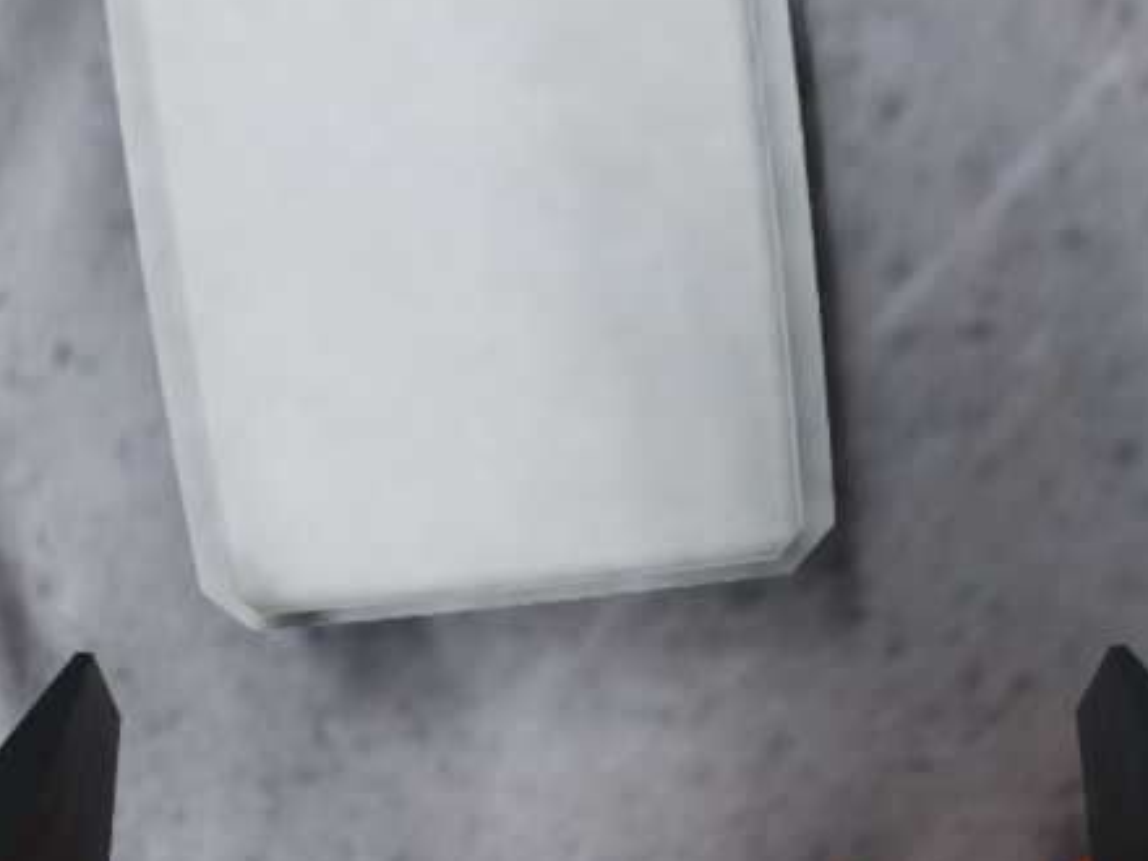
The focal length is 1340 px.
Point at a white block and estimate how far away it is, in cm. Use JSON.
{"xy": [567, 97], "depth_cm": 12.3}
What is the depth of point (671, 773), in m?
0.166
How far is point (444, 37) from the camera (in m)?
0.122
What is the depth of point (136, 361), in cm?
15.6
